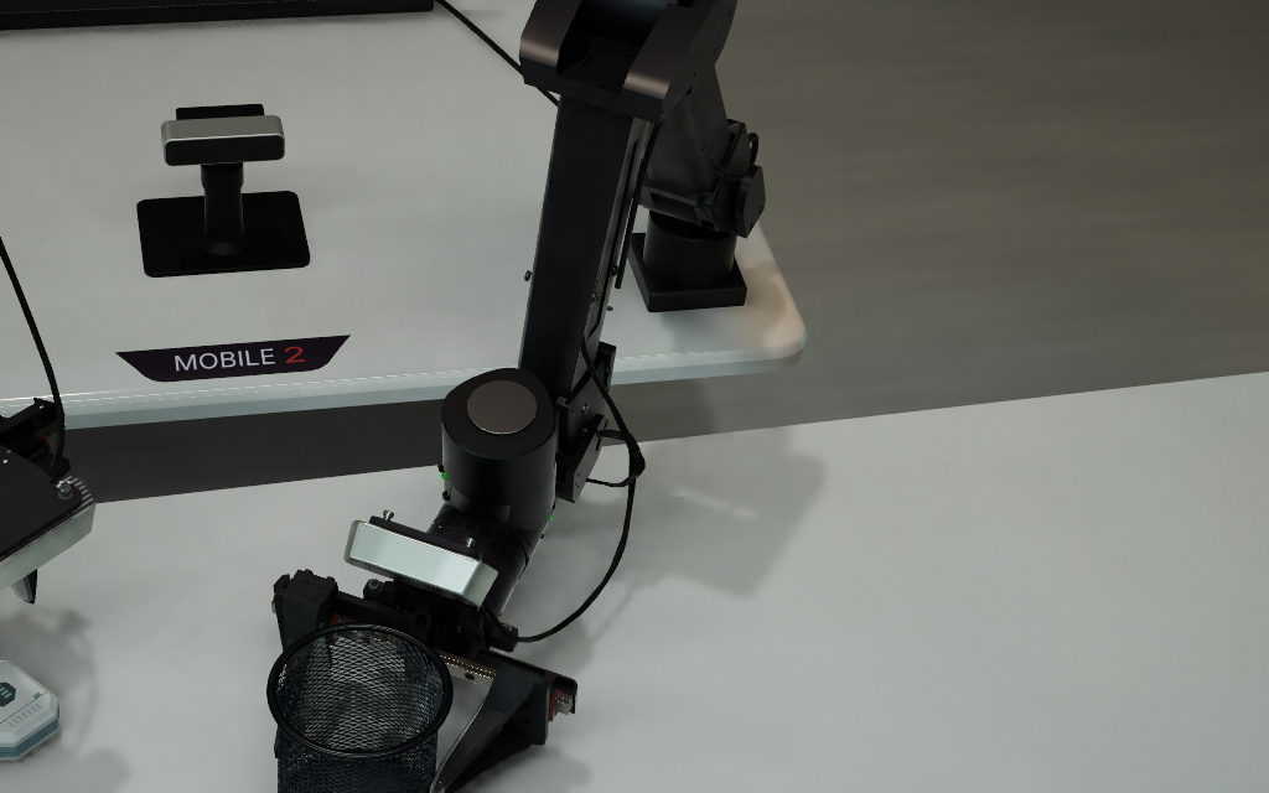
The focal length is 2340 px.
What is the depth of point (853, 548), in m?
1.419
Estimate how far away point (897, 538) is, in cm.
143.0
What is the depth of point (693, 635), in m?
1.349
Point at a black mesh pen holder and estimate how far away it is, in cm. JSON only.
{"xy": [374, 757], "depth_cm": 112.8}
